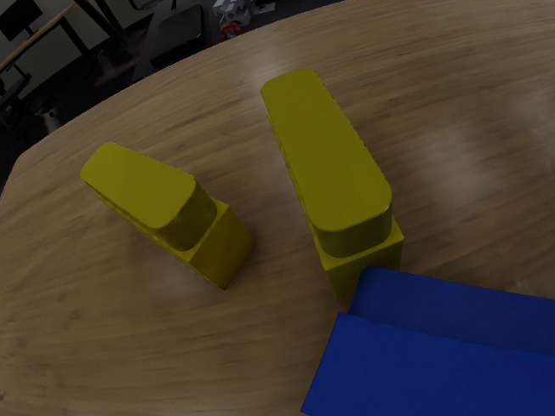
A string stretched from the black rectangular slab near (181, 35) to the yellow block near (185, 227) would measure 46.3 cm.
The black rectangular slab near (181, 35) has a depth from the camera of 46.1 cm.
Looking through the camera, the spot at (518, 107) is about 16.4 cm away.
